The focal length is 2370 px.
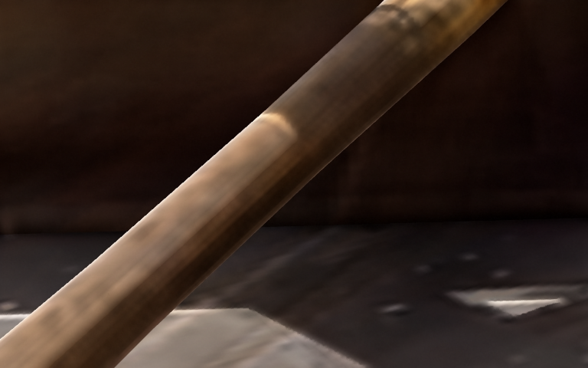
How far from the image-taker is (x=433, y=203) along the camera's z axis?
27.43 inches

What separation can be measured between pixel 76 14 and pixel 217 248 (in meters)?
0.11

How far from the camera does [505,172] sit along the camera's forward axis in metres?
0.69

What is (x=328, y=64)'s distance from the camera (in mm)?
627

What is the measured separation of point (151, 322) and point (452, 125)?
14.0 centimetres

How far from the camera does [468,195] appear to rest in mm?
696

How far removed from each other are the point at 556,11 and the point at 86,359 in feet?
0.60

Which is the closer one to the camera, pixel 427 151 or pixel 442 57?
pixel 442 57

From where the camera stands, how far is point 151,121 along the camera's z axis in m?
0.68

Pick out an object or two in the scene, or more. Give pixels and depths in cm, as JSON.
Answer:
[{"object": "wooden stick", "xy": [164, 254], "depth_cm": 58.6}]

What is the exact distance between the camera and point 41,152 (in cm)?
68.6

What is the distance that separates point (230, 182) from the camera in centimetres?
60.0

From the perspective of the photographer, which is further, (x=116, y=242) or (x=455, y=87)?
(x=455, y=87)

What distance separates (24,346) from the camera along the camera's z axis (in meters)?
0.57

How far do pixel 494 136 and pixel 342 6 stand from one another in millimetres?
60

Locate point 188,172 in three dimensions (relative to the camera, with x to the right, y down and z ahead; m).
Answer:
(-0.031, -0.003, 0.690)

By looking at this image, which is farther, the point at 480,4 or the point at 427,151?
the point at 427,151

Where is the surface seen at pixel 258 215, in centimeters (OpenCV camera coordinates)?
(-0.9, 0.8, 60.4)
